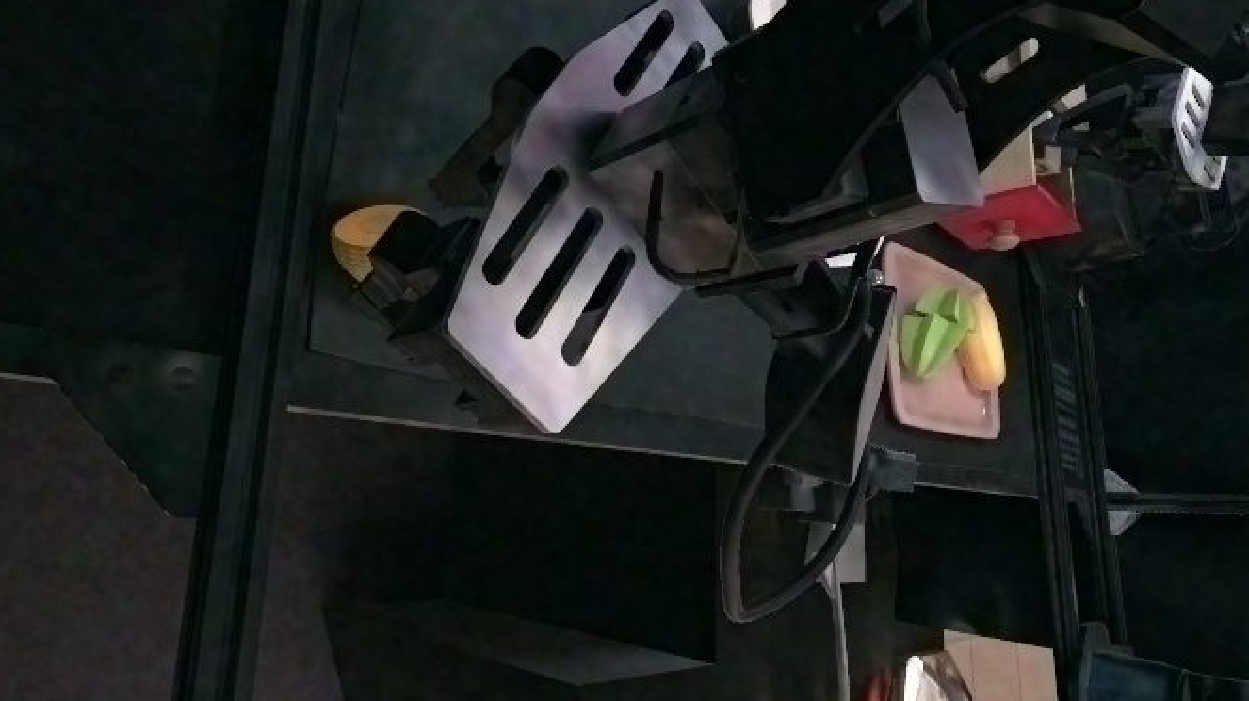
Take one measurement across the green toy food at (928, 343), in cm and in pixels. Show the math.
Actual size ≈ 5.2 cm
Opposite edges: (917, 376), (938, 314)
Apparent size = √((938 - 917)² + (376 - 314)²) = 65 px
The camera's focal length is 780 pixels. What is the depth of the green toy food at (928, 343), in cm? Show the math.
Distance from the camera = focal length · actual size / apparent size = 780 · 5.2 / 65 = 62.4 cm
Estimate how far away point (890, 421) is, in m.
0.617
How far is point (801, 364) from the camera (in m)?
0.213
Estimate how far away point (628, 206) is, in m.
0.204
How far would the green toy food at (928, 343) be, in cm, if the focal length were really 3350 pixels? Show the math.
Distance from the camera = focal length · actual size / apparent size = 3350 · 5.2 / 65 = 268.0 cm
